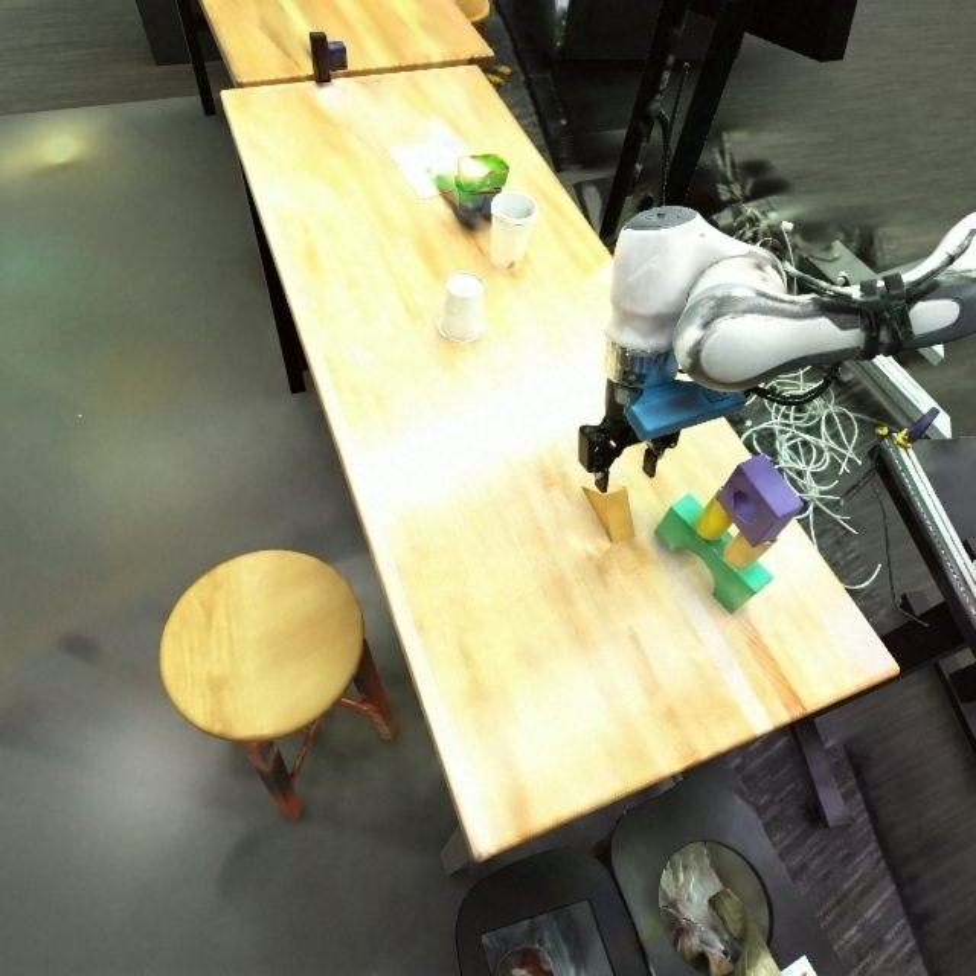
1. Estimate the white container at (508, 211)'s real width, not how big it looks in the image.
6.4 cm.
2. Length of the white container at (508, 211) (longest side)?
12.7 cm.
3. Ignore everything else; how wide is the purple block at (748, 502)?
8.1 cm.
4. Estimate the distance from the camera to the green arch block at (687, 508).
88.0 cm.
